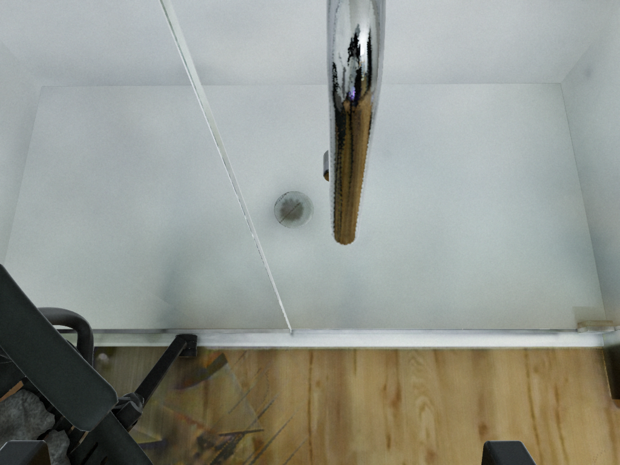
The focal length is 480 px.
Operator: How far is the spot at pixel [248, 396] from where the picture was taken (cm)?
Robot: 118.1
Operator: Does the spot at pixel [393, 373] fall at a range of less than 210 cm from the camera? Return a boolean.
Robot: true
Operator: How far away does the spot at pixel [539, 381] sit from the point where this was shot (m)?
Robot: 1.184
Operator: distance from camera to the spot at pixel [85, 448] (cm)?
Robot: 70.4
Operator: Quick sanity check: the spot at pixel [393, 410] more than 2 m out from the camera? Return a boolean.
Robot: false
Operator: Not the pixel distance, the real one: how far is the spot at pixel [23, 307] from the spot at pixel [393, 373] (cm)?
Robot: 87.8
